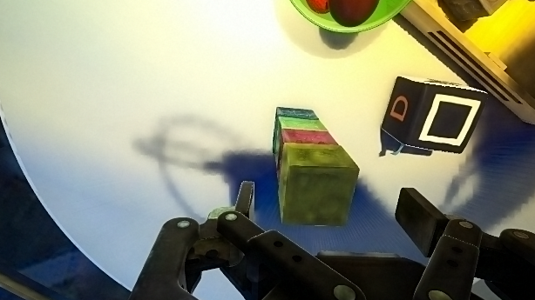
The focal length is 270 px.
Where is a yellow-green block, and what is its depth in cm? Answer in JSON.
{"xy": [322, 185], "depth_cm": 21.0}
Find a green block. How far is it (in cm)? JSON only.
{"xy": [312, 126], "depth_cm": 31.9}
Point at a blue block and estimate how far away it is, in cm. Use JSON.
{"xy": [299, 113], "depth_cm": 37.9}
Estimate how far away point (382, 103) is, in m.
0.393
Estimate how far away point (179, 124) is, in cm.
40.4
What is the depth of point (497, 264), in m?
0.109
